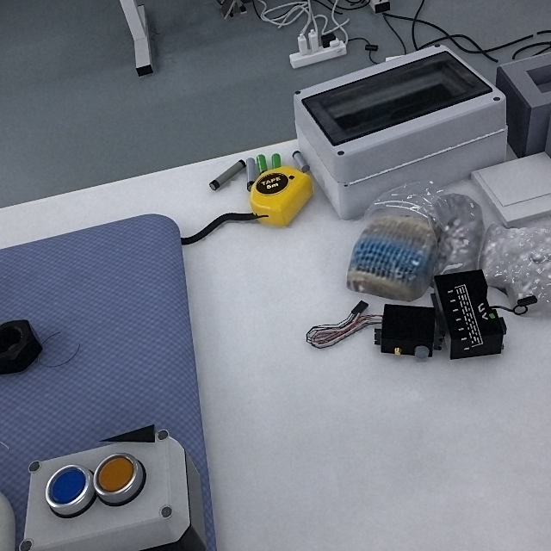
Let me know how far beyond the black servo motor at (409,330) the electrical box at (408,126) sits along the viewing direction. Give it in cm. 9.6
From where the camera is, is the black electronic module at (455,304) the more distant one compared to pixel (359,529)? Yes
Of pixel (545,82) and pixel (153,533), which lies nearer to the camera? pixel (153,533)
distance the electrical box at (408,126) and the black servo motor at (409,330)
Give it in cm. 21.5
